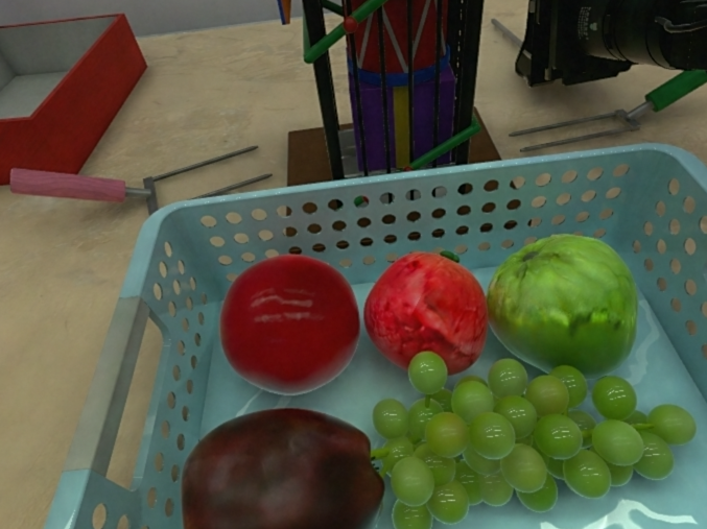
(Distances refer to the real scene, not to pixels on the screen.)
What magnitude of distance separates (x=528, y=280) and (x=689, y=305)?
96 mm

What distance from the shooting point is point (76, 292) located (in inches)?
13.36

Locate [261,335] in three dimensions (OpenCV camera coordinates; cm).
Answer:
(-4.3, 3.3, 21.9)

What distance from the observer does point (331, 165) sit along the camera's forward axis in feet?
1.032

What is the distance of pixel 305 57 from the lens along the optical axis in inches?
10.00

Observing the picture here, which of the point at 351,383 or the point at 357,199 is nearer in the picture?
the point at 351,383

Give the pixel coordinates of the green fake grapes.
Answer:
(517, 439)

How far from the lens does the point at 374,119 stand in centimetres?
31.0

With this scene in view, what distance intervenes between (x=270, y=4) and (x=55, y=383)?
0.586m

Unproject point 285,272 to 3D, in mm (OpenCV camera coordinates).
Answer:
(-34, 4, 232)

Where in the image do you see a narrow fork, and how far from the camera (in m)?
[682, 79], 0.379 m

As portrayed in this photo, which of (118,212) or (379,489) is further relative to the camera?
(118,212)

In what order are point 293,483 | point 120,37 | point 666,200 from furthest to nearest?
point 120,37
point 666,200
point 293,483

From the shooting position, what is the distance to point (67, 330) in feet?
1.041

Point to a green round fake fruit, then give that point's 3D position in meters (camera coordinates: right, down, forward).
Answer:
[573,304], at (0.099, 0.018, 0.211)

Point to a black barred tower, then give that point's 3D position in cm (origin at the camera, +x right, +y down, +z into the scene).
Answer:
[305,161], at (-4.1, -8.8, 39.7)

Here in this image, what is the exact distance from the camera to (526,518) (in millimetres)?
214

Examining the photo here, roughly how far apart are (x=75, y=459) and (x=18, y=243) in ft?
0.938

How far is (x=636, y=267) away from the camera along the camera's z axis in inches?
11.30

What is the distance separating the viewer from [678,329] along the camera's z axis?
0.256 metres

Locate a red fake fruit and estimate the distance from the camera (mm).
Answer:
(449,307), 221 mm

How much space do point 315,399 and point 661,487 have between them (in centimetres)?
17.0
